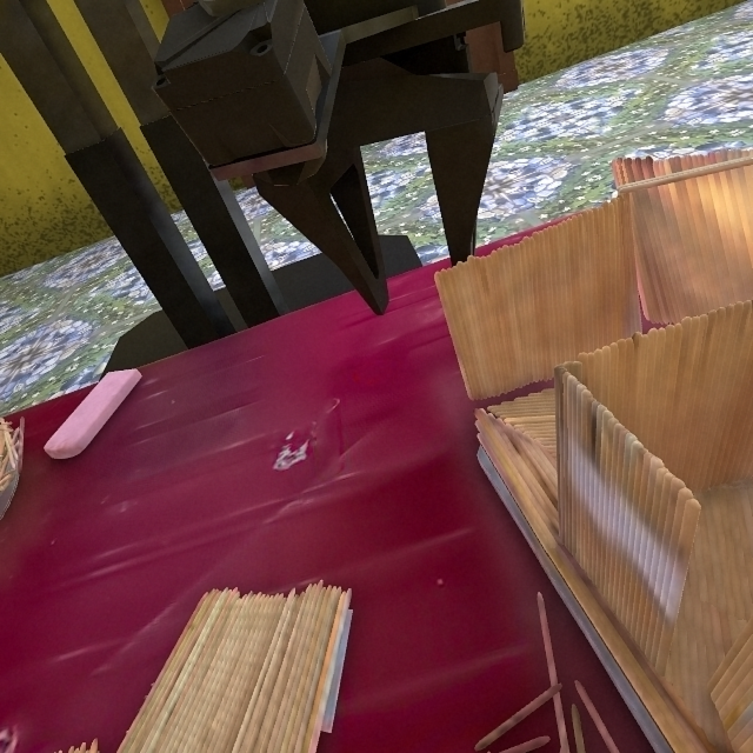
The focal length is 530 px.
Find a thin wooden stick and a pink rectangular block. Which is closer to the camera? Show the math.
Thin wooden stick: pixel (491, 737), depth ~ 12.7 cm
Pink rectangular block: pixel (94, 419), depth ~ 29.0 cm
Comparison: 12.7 < 29.0
Answer: thin wooden stick
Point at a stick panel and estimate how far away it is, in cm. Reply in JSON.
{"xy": [287, 691], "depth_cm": 14.9}
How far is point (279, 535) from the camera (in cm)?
19.8
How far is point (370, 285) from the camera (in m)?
0.216
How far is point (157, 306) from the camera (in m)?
1.766
